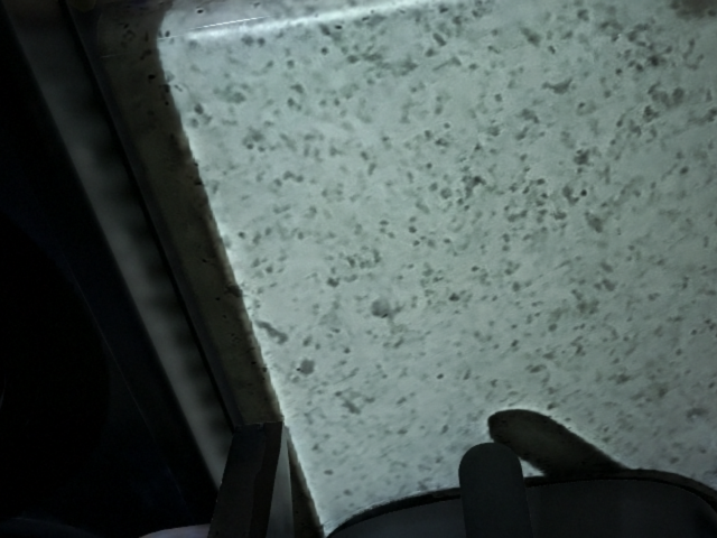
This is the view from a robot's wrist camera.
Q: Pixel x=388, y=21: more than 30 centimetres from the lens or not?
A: yes
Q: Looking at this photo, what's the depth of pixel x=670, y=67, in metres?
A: 0.403 metres
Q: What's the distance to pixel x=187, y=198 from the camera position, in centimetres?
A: 44.6 centimetres
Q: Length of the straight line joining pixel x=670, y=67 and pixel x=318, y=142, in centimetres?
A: 14.6 centimetres
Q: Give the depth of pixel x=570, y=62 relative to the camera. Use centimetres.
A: 40.1 centimetres
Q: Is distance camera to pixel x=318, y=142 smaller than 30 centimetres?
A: no
